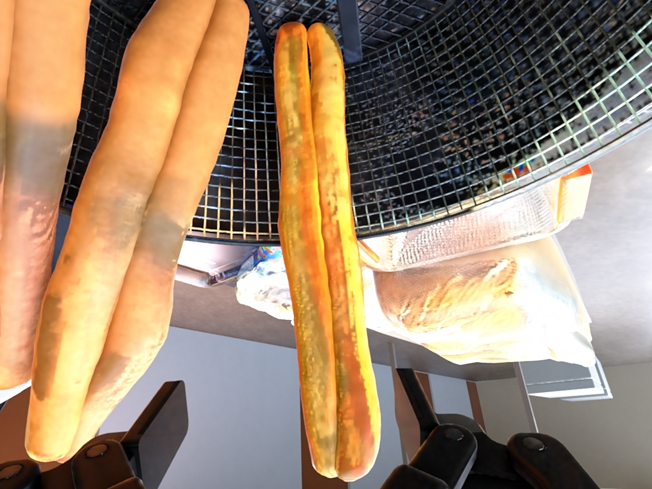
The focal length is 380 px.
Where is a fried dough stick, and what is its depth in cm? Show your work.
Pixel: (343, 369)
Endpoints: (298, 22), (345, 481)
Size in pixels = √((345 − 298)² + (481 − 22)²) = 461 px
Actual size ≈ 35.3 cm
Distance = focal length × actual size / size in pixels = 380 × 35.3 / 461 = 29.1 cm
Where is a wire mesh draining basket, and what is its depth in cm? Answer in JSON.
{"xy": [349, 20], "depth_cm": 33.5}
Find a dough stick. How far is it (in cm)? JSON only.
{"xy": [107, 316], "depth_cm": 24.3}
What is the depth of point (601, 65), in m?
0.24
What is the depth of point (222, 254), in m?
0.64
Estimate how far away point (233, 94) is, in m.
0.29
